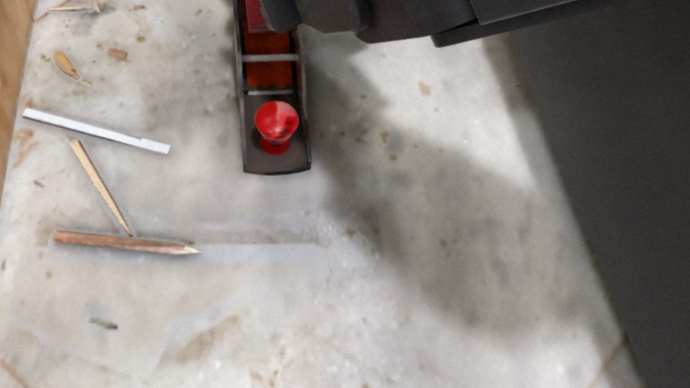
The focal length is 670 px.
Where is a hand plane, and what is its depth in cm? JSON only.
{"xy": [272, 144], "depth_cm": 47.4}
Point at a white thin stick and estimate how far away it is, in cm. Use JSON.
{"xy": [160, 149], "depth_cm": 47.9}
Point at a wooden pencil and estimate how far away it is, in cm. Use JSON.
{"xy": [178, 249], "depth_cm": 43.9}
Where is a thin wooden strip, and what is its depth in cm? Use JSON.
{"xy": [100, 184], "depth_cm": 46.1}
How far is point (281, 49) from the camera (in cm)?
51.5
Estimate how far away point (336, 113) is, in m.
0.512
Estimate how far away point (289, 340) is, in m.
0.423
